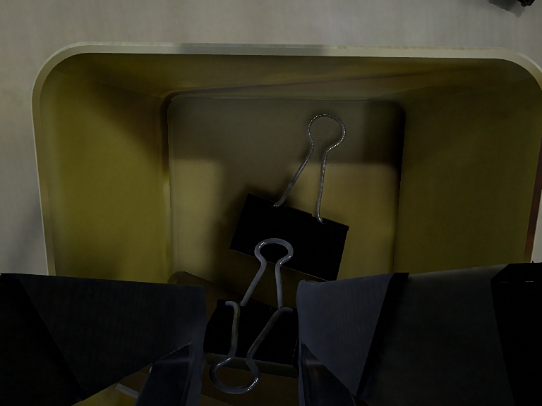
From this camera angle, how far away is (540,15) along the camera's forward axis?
0.185m

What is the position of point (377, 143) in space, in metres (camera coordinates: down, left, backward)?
(-0.029, -0.051, -0.196)

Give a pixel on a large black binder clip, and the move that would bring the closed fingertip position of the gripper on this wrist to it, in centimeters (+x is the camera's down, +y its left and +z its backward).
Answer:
(324,259), offset (0.4, -2.9, -10.6)

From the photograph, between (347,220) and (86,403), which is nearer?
(86,403)

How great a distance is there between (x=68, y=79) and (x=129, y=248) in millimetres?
70

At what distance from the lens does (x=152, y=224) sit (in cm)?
17.8

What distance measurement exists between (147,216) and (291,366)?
0.114 meters

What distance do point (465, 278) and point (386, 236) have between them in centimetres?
19.4

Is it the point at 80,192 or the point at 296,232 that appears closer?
the point at 80,192

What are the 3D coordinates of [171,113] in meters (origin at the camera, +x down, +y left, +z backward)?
(-0.043, 0.047, -0.195)

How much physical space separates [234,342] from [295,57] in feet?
0.215

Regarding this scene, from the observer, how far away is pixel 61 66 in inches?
3.93

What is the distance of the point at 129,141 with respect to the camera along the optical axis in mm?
152

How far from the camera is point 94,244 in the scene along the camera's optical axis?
0.128 meters

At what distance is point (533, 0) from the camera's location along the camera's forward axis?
0.574 ft

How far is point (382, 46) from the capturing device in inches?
3.75

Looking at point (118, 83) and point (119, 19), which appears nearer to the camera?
point (118, 83)

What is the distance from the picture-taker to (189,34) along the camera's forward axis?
191mm
